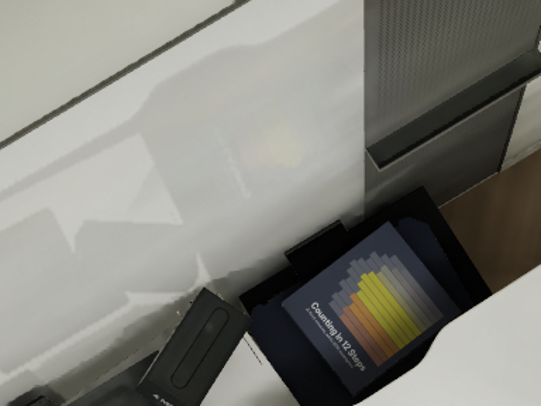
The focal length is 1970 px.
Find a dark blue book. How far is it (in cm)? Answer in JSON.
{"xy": [390, 312], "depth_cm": 338.5}
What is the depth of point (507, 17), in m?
2.80
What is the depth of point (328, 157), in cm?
298.7
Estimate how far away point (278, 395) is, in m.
3.36
